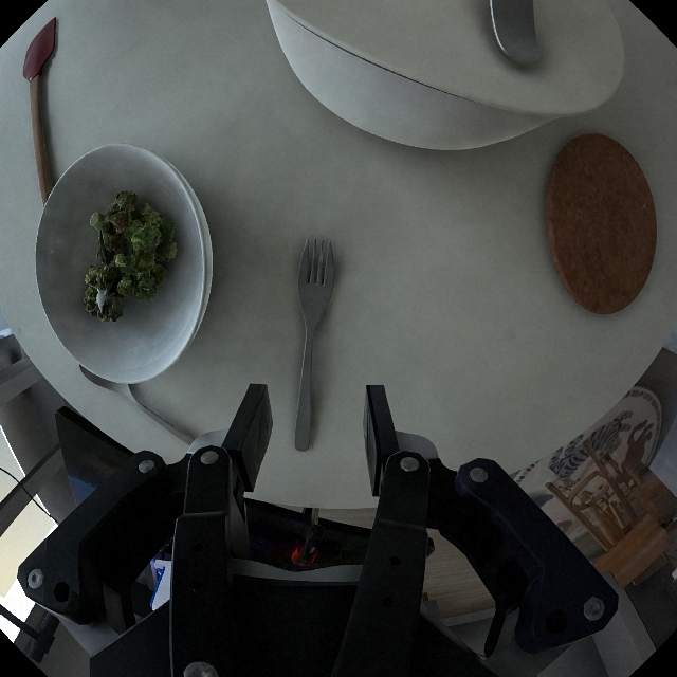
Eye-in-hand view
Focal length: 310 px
Which is farther out, the silver fork near (322, 293) or the spot at pixel (501, 497)?
[A] the spot at pixel (501, 497)
[B] the silver fork near (322, 293)
-> B
How far is the green vegetable near (97, 295) from me, looking through this camera?
[A] 70.2 centimetres
[B] 36.5 centimetres
[C] 19.0 centimetres
-> C
ok so the green broccoli near (152, 243) and the silver spoon near (171, 428), which one is further away from the camera in this shot
[A] the green broccoli
[B] the silver spoon
-> B
Compute the norm of the vector from the cork trivet near (593, 260) to the green broccoli near (152, 243).
[A] 18.0 centimetres
[B] 37.0 centimetres
[C] 76.2 centimetres
-> B
Estimate how far from the lens the spatula near (39, 167) is.
[A] 16.9 centimetres
[B] 31.5 centimetres
-> A
So which is further, the spot at pixel (61, 264) or the spot at pixel (426, 63)?
[A] the spot at pixel (426, 63)
[B] the spot at pixel (61, 264)
-> B
